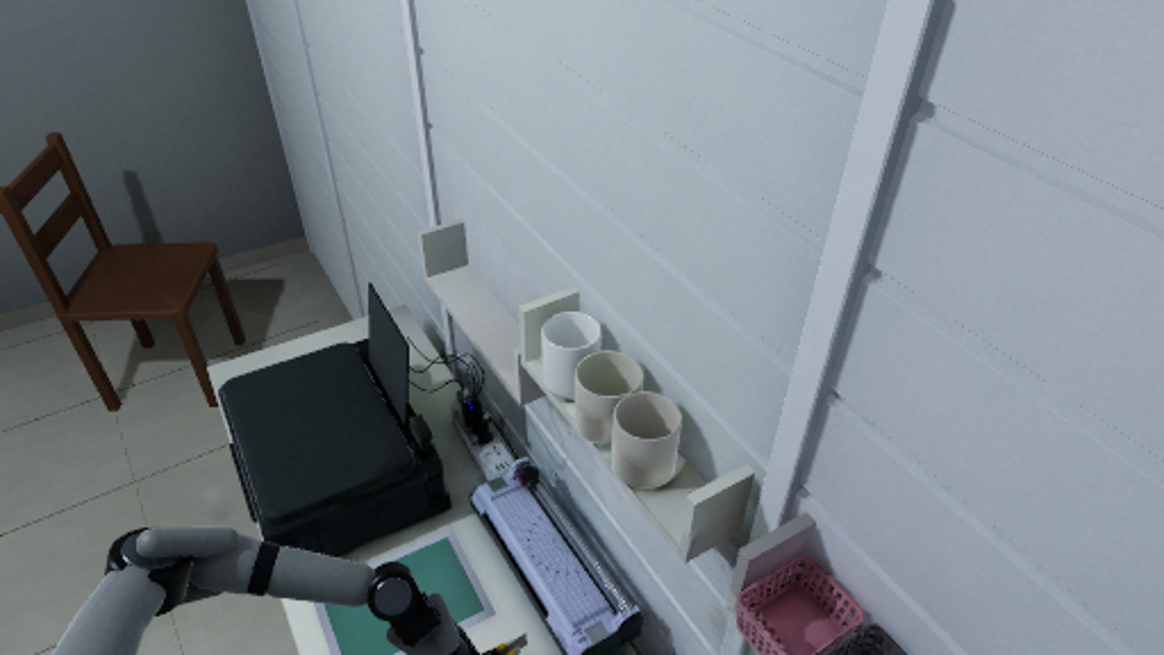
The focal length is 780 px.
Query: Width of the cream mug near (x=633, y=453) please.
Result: Looks like 0.081 meters.
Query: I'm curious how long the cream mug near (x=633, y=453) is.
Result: Around 0.124 meters long.
